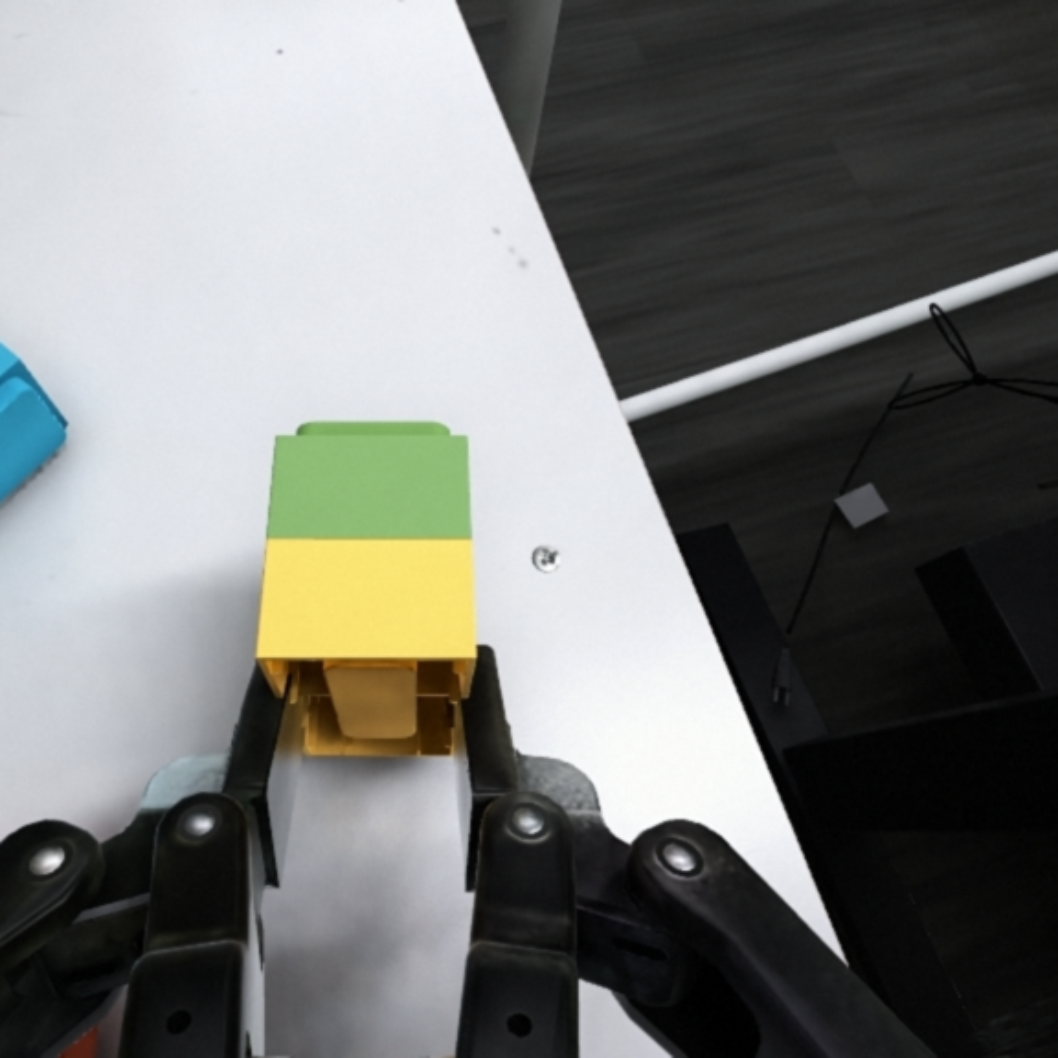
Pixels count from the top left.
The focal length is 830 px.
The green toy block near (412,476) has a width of 3.2cm.
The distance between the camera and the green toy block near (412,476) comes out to 13.2cm.
